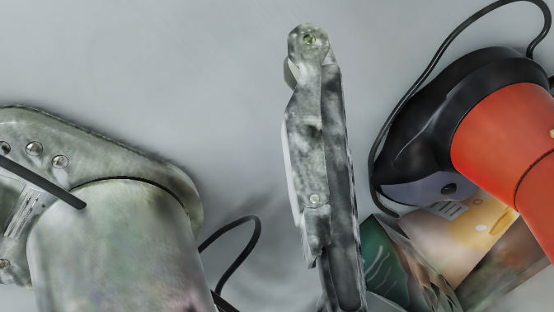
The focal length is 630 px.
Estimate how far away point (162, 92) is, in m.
0.510
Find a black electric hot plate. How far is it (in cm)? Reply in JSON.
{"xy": [429, 177], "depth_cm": 60.7}
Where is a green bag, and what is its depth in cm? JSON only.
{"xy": [401, 274], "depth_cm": 60.4}
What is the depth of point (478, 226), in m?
0.655
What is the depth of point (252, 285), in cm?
69.1
